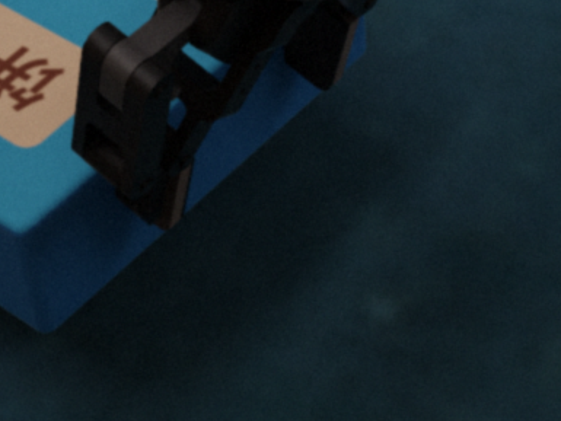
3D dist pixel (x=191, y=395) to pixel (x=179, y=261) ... 5.7 centimeters
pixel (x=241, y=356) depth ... 75.3 centimeters
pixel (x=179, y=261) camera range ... 78.0 centimeters
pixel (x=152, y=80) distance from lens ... 60.4 centimeters
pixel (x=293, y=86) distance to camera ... 75.6 centimeters
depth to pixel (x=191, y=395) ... 74.4 centimeters
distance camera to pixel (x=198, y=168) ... 73.2 centimeters
